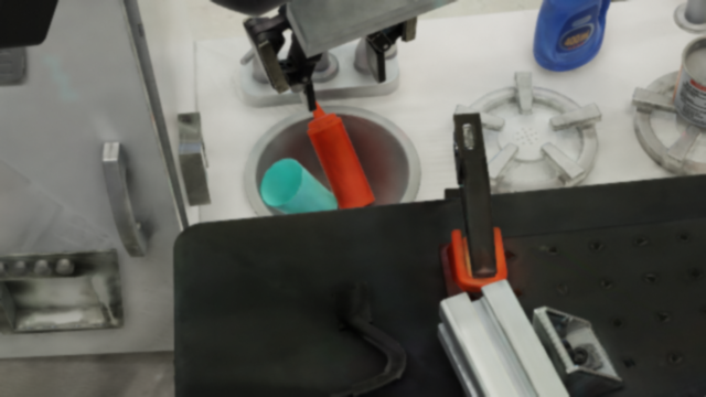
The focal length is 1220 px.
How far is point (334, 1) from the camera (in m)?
0.83
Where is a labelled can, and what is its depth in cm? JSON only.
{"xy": [688, 102], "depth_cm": 111.3}
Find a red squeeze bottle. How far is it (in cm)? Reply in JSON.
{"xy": [334, 157], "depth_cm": 115.2}
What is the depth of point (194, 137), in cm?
100.2
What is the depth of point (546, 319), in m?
0.62
